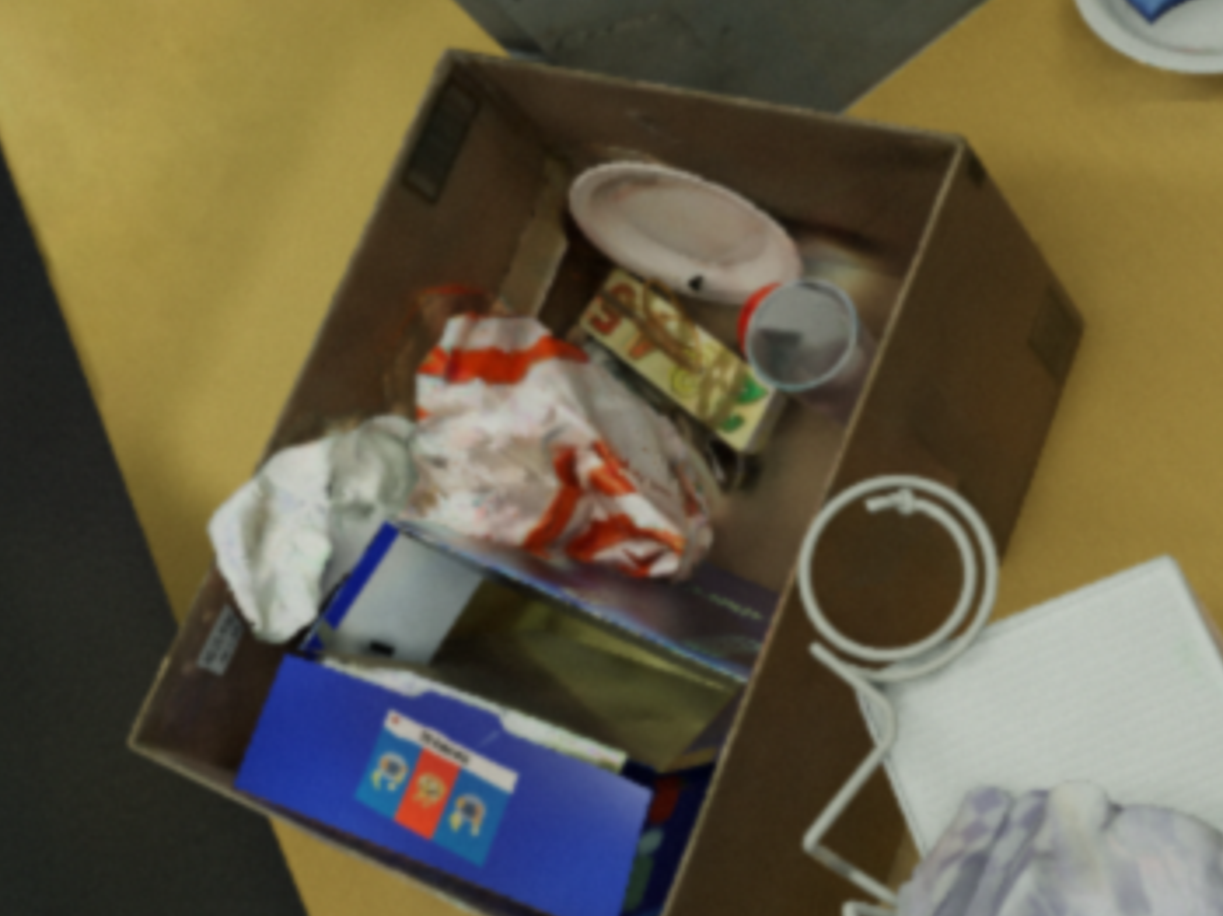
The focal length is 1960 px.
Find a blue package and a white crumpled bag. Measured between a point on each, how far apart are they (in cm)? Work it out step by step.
Blue package: at (627, 833), depth ≈ 99.7 cm
White crumpled bag: at (263, 543), depth ≈ 114.2 cm
Gap in the image plane ≈ 24.9 cm
Depth gap = 114.2 - 99.7 = 14.5 cm
Straight-line distance = √(gap in the image plane² + depth gap²) = √(24.9² + 14.5²) = 28.8 cm
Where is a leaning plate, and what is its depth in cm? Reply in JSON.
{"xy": [721, 229], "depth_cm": 132.3}
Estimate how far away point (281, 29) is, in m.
1.690
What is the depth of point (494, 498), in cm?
114.3
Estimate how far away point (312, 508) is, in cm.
114.2
